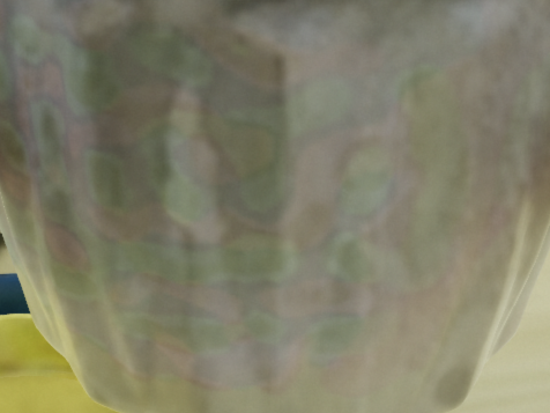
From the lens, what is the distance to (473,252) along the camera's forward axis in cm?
9.1

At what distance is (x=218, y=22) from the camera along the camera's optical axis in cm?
6.9

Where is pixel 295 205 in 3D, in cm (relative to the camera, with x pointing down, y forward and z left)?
(0.0, 7.9, -0.2)

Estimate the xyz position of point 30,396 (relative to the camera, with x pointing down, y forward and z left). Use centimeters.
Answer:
(4.6, 18.9, 5.9)

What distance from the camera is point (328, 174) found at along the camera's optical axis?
7.8 cm

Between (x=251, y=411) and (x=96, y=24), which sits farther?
(x=251, y=411)

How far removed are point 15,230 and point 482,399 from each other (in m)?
0.143

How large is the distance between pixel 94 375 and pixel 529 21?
7.2 cm

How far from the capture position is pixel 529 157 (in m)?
0.089

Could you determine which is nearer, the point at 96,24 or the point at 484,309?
the point at 96,24

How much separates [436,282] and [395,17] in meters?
0.033

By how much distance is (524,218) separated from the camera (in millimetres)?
95

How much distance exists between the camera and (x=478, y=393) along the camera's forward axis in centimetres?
20.6

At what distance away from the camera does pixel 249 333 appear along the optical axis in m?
0.091

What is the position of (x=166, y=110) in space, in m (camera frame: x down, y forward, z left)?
(-0.009, 0.076, 0.011)

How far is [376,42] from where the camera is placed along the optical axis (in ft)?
0.235

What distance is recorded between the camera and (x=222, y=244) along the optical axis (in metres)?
0.084

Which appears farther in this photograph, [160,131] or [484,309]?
[484,309]

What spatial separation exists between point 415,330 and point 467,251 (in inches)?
0.48

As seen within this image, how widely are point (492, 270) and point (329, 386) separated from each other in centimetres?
2.5
